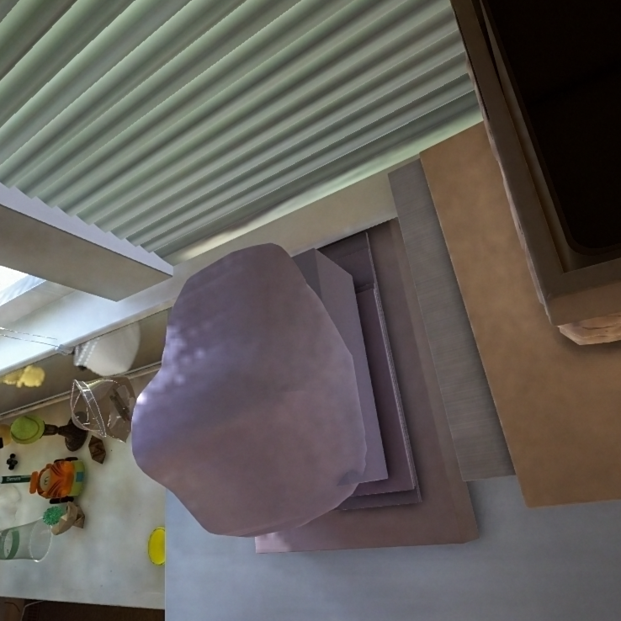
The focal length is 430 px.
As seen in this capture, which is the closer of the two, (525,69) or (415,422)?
(525,69)

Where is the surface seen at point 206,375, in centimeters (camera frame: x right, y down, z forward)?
(-6.3, 4.0, 26.1)

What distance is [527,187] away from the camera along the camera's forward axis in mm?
159

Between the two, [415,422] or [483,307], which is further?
[415,422]

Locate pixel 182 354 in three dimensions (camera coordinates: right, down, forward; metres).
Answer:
(-0.092, 0.032, 0.307)

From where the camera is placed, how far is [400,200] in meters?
0.334

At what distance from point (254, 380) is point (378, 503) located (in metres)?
0.176

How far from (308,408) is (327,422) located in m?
0.018

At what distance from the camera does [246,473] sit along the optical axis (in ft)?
0.875

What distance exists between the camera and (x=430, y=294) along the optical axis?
11.86 inches

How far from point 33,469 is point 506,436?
1243 mm

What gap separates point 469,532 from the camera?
0.326 metres

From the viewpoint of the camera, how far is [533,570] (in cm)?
32.6

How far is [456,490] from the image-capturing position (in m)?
0.334

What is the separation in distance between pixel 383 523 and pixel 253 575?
0.604ft

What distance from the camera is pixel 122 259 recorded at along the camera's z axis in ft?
1.610

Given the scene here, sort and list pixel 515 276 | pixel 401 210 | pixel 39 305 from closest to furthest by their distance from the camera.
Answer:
pixel 515 276 → pixel 401 210 → pixel 39 305
